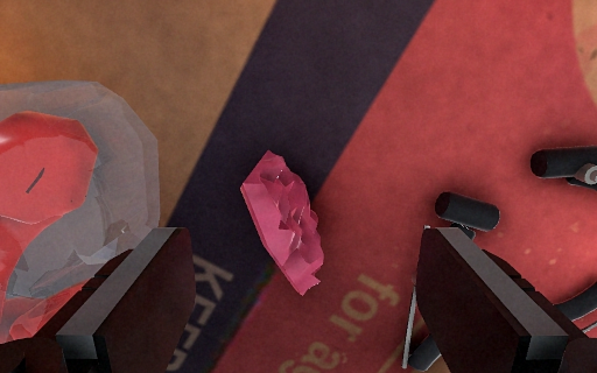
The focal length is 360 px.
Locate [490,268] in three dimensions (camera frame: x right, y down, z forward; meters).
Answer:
(0.034, 0.015, 0.063)

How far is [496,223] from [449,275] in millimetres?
102

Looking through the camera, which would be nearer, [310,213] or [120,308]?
[120,308]

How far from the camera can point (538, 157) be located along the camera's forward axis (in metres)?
0.153

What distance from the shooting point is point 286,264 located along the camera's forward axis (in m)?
0.129

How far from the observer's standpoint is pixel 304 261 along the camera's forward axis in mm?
131

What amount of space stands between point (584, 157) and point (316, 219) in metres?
0.113

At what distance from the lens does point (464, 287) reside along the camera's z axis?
0.063 metres

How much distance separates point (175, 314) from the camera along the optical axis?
7.5cm

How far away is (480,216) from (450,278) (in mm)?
98

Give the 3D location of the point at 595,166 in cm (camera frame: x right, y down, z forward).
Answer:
(11.9, -0.8, 14.4)

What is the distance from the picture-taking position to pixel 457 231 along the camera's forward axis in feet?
0.255

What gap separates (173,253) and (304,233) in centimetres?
7.5

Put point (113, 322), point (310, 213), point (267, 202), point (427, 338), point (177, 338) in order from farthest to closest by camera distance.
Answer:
point (427, 338)
point (310, 213)
point (267, 202)
point (177, 338)
point (113, 322)

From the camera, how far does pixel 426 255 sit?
0.268 feet

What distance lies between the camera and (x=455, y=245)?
7.2cm

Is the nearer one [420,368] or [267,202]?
[267,202]
